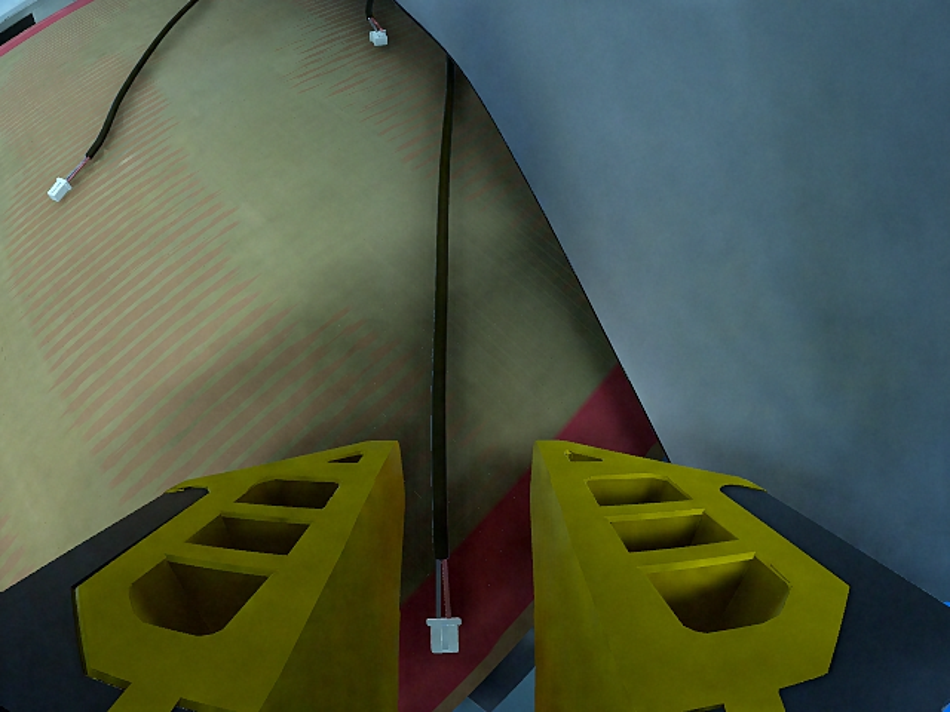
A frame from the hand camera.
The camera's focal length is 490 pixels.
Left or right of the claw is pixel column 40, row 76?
left
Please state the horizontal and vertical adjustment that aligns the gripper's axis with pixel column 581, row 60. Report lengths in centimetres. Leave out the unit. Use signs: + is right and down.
[1.7, -6.4]
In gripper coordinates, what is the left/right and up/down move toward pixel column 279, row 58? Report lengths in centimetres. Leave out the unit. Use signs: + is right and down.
[-7.6, -8.5]
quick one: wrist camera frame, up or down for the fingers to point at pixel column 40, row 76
up
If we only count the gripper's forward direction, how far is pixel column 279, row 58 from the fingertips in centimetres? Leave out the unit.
13.1
